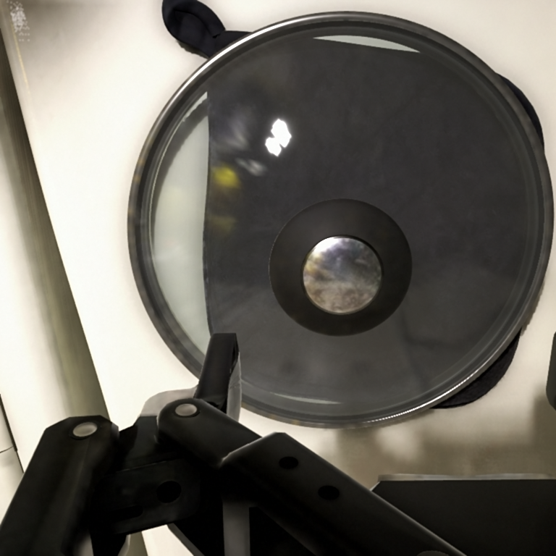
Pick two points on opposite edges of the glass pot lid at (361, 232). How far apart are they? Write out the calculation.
Physical size ≈ 18.8 cm
Edge pixels: (164, 105), (517, 332)
Size in pixels = √((517 - 164)² + (332 - 105)²) = 420 px
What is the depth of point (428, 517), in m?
0.088
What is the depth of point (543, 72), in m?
0.268
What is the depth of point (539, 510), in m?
0.089
